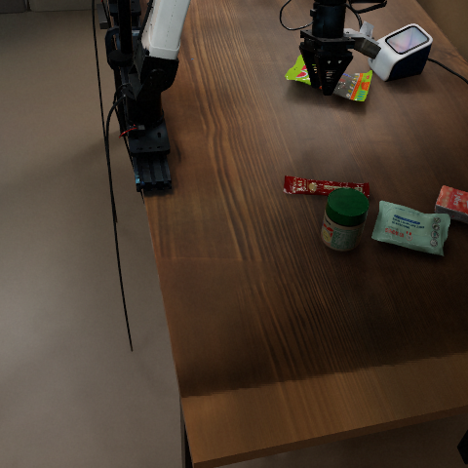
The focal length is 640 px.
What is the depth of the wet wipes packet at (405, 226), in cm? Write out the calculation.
Real size ≈ 12.1 cm
Edges: (376, 221), (447, 235)
Apparent size = √((447 - 376)² + (235 - 221)²) = 72 px
Depth = focal length · real size / apparent size = 640 · 12.1 / 72 = 107.6 cm
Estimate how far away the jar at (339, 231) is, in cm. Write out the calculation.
Real size ≈ 6.4 cm
Edges: (321, 228), (361, 236)
Apparent size = √((361 - 321)² + (236 - 228)²) = 41 px
Depth = focal length · real size / apparent size = 640 · 6.4 / 41 = 99.9 cm
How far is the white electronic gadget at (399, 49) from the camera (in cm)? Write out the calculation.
Real size ≈ 10.6 cm
Edges: (391, 33), (412, 75)
Apparent size = √((412 - 391)² + (75 - 33)²) = 47 px
Depth = focal length · real size / apparent size = 640 · 10.6 / 47 = 144.3 cm
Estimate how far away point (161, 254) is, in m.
1.016
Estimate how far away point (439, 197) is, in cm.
112.7
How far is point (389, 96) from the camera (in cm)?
139.2
